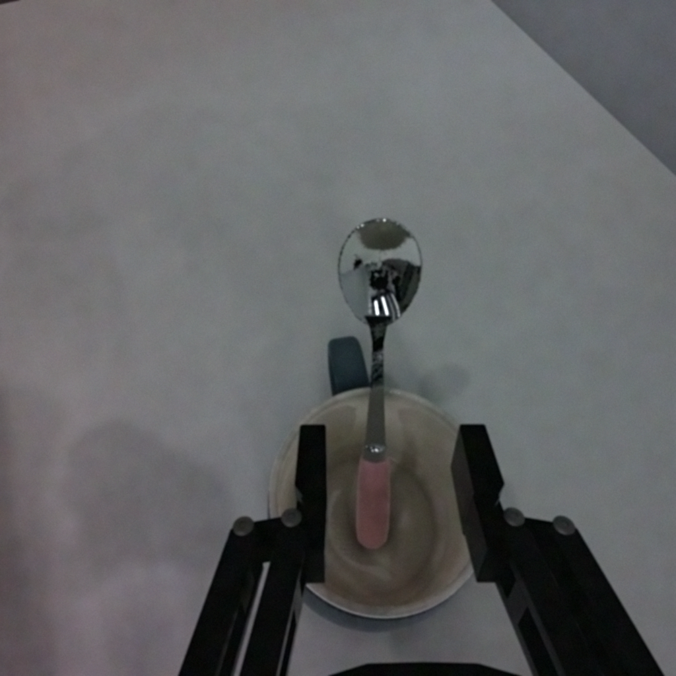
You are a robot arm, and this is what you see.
**What's the depth of the spoon at pixel (x=389, y=247) in this frame? Round it.**
16cm

**how far between the spoon at pixel (x=389, y=247) and the point at (x=465, y=133)
Round it.**
28cm

**If you measured from the camera, would the point at (x=397, y=468) or the point at (x=504, y=0) be closer?**
The point at (x=397, y=468)

